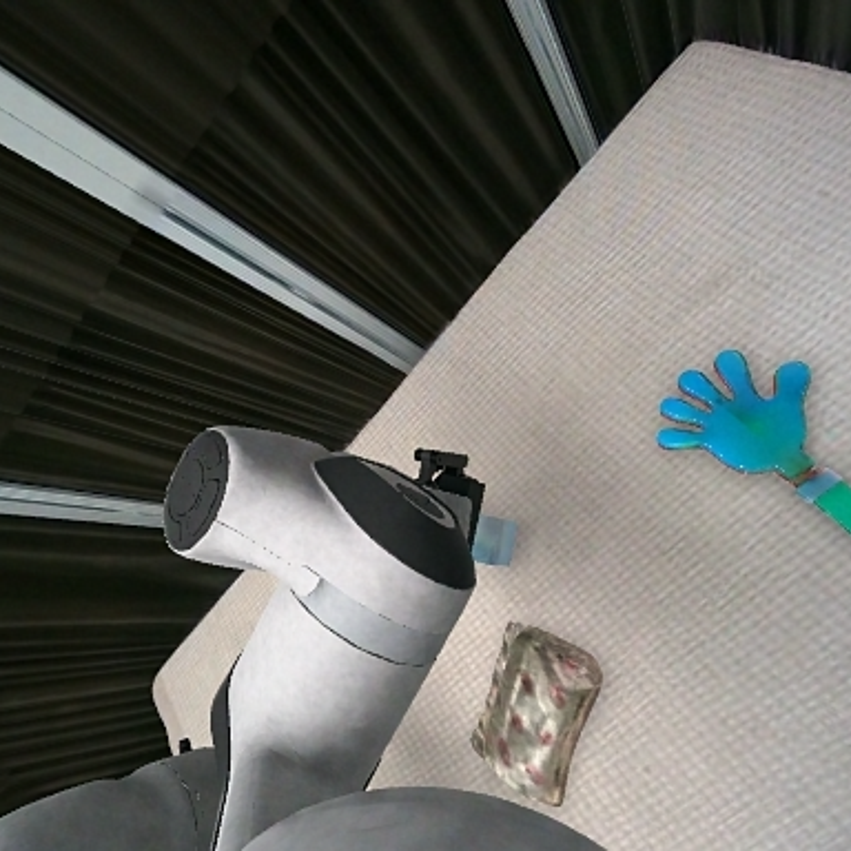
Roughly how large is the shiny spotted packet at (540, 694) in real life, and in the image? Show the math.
Physical size ≈ 14.8 cm
Edge pixels: (510, 786), (560, 638)
Apparent size = √((560 − 510)² + (786 − 638)²) = 156 px
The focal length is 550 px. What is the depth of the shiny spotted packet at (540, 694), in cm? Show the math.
Distance = focal length × physical size / apparent size = 550 × 14.8 / 156 = 52.2 cm
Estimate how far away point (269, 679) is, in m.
0.28
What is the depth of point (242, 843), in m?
0.20
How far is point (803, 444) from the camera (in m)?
0.47
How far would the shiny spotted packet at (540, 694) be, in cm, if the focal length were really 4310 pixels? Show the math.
Distance = focal length × physical size / apparent size = 4310 × 14.8 / 156 = 408.9 cm
